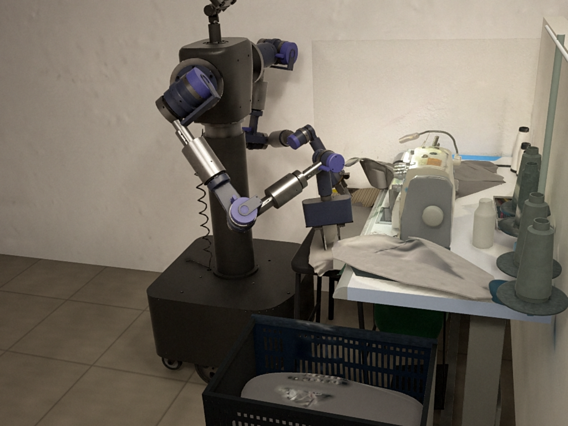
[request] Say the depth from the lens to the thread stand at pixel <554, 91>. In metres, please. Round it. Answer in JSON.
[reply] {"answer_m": 1.3}
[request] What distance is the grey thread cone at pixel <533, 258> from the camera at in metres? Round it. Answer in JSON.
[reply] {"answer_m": 1.2}
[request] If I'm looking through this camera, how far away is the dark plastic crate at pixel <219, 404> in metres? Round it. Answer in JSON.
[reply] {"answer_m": 1.5}
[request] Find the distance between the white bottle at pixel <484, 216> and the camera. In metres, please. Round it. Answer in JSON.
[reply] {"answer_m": 1.7}
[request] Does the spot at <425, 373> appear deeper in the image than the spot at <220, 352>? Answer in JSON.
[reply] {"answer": false}
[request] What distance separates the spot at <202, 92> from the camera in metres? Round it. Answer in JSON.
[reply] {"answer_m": 1.7}
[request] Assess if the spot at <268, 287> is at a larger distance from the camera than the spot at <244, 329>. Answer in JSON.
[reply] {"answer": true}
